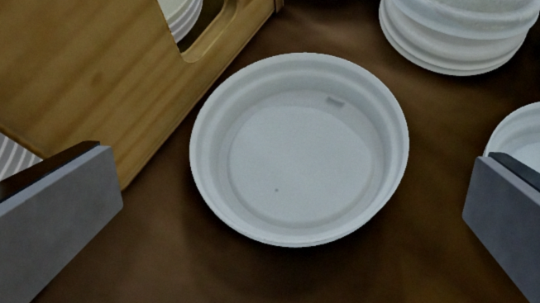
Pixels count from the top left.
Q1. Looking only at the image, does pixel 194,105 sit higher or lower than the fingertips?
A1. higher

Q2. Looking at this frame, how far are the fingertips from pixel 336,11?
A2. around 0.15 metres

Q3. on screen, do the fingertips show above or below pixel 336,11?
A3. below

